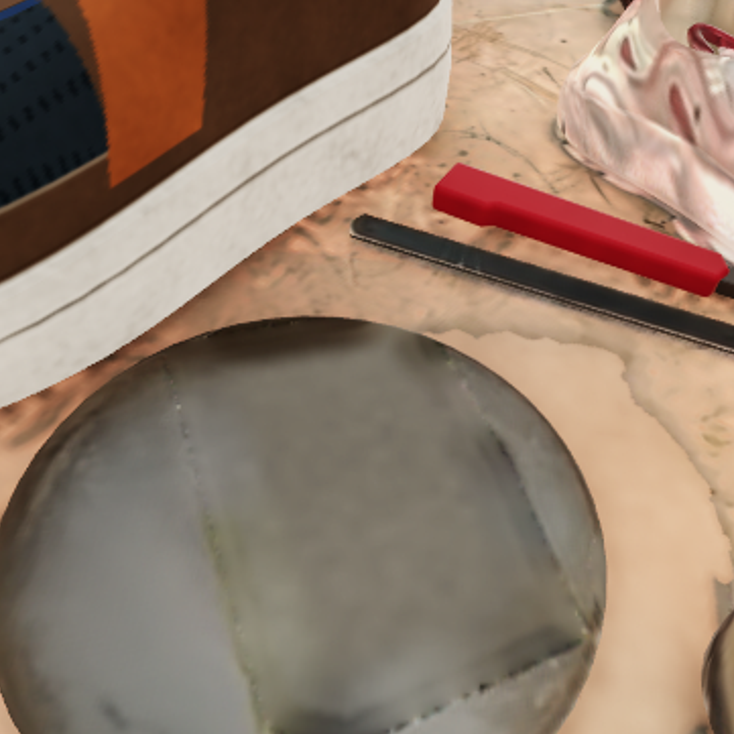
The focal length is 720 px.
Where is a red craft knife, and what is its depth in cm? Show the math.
Location: (576, 230)
Opposite edges: (628, 272), (644, 225)
Size in the image = √((644 − 628)² + (272 − 225)²) = 50 px
Actual size ≈ 1.8 cm
Distance from the camera = focal length × actual size ÷ size in the image = 720 × 1.8 ÷ 50 = 25.9 cm
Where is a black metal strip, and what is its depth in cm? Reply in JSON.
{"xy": [682, 326], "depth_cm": 23.6}
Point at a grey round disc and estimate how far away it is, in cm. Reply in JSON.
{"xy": [269, 694], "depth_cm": 14.3}
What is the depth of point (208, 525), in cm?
16.2
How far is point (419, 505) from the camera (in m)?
0.173
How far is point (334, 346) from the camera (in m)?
0.200
